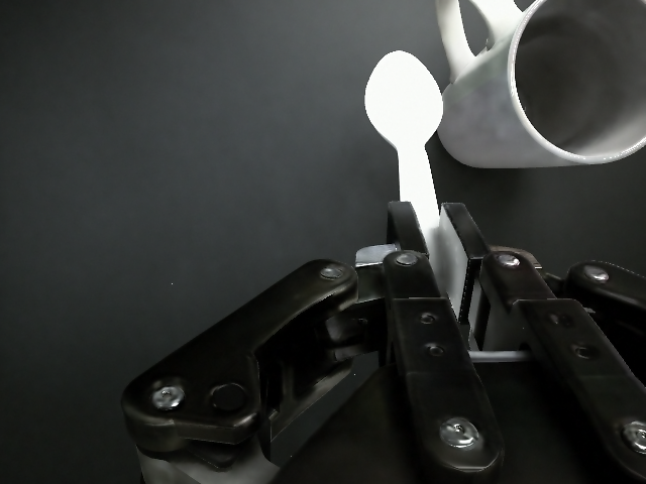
1. What's the distance from my viewpoint to the point at (x=531, y=31)?
roughly 289 millimetres
2. How far does the camera sit from the point at (x=94, y=24)?
roughly 334 millimetres
3. How far into the scene is the point at (x=195, y=190), counting from the camera?
roughly 347 millimetres
4. Depth to the point at (x=417, y=4), please.
roughly 355 millimetres
5. Let me know the depth of the point at (x=18, y=458).
roughly 346 millimetres
